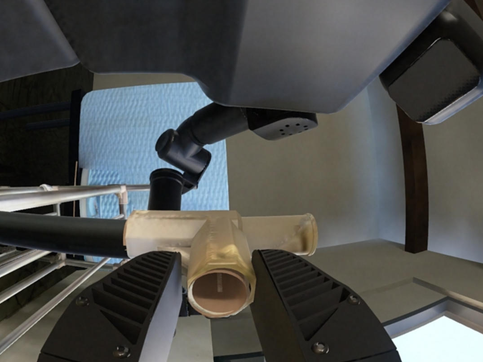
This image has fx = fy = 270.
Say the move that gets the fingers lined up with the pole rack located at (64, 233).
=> 78 mm to the left / 4 mm up
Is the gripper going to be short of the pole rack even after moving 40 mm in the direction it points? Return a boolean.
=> false
